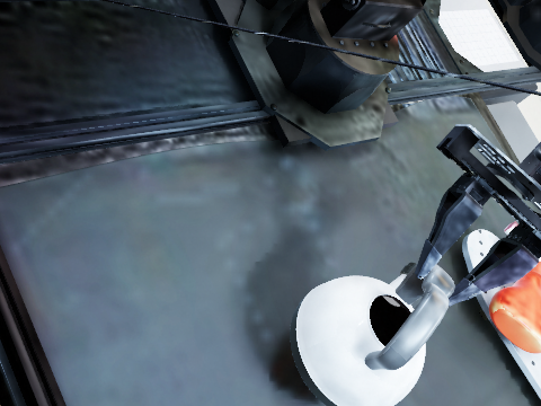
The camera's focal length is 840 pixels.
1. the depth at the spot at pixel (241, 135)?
Roughly 88.0 cm.
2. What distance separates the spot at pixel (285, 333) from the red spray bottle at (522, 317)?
The distance is about 27.0 cm.
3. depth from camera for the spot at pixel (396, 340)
The spot at pixel (396, 340) sits about 64.9 cm away.
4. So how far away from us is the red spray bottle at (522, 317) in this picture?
About 88.5 cm.
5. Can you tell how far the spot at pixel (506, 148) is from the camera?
115.0 cm from the camera.
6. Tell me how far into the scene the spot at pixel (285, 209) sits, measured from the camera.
86.3 cm or so.
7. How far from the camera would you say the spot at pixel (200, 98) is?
Its depth is about 87.3 cm.
